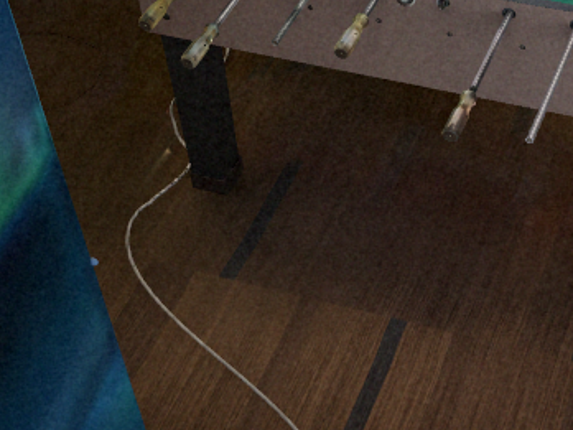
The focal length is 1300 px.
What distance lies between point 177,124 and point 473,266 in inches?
40.56

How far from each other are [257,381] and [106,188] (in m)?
0.83

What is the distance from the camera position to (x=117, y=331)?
10.941 ft

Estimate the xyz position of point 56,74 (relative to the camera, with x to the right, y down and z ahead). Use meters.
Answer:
(-0.707, -0.433, 4.072)

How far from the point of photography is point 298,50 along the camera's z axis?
3073 mm

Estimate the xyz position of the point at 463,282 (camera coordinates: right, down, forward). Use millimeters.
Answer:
(450, 173, 3306)

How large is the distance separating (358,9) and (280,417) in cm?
96.9

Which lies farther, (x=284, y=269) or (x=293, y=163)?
(x=293, y=163)

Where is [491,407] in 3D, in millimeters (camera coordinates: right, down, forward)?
(477, 449, 3038)

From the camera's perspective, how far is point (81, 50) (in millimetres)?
4144

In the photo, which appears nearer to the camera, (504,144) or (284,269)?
(284,269)

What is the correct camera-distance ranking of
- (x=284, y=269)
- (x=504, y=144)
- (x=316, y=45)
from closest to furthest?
(x=316, y=45), (x=284, y=269), (x=504, y=144)

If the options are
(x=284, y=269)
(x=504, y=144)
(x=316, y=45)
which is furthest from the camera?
(x=504, y=144)

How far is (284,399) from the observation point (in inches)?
123.21

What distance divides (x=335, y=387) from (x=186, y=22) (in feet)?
3.11

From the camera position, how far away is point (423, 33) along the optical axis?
9.419 feet

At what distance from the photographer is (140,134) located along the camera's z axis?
3838 millimetres

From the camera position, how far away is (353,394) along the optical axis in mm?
3114

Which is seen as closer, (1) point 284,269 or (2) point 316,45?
(2) point 316,45

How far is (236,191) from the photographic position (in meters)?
3.63

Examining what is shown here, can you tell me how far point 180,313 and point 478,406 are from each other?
800 mm

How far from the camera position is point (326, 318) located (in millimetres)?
3281

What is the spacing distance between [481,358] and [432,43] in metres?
0.79
